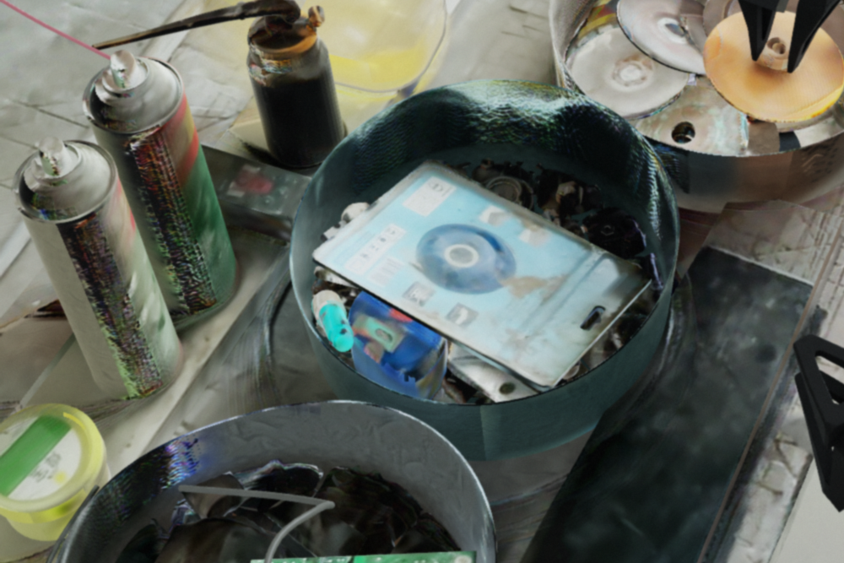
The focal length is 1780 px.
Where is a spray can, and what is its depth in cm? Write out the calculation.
Position in the image: (68, 225)
Endpoints: (53, 287), (144, 246)
Apparent span = √((144 - 53)² + (287 - 246)²) = 100 px
Real span ≈ 6.4 cm
Depth = focal length × real span / apparent span = 1780 × 6.4 / 100 = 113.9 cm
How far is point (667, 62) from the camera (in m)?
1.408
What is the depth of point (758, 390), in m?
1.251
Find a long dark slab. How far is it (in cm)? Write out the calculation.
Position in the image: (625, 492)
Endpoints: (618, 399), (740, 468)
Apparent span = √((740 - 618)² + (468 - 399)²) = 140 px
Real span ≈ 9.8 cm
Depth = focal length × real span / apparent span = 1780 × 9.8 / 140 = 124.6 cm
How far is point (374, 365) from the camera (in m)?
1.228
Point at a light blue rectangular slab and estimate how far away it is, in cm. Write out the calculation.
Position in the image: (466, 267)
Endpoints: (366, 208), (601, 335)
Apparent span = √((601 - 366)² + (335 - 208)²) = 267 px
Real span ≈ 20.4 cm
Depth = focal length × real span / apparent span = 1780 × 20.4 / 267 = 136.0 cm
